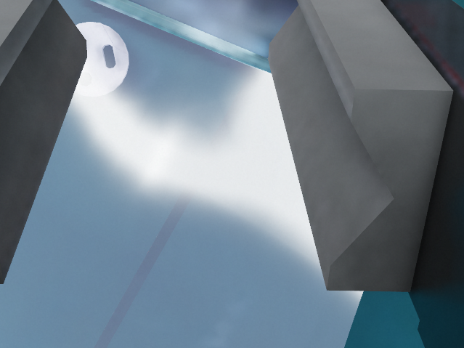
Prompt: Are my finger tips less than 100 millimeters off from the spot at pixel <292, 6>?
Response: Yes

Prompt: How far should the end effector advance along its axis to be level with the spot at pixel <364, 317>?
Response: Approx. 39 millimeters.

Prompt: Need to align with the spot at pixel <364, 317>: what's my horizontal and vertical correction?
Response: Roughly 48 millimeters right and 94 millimeters down.

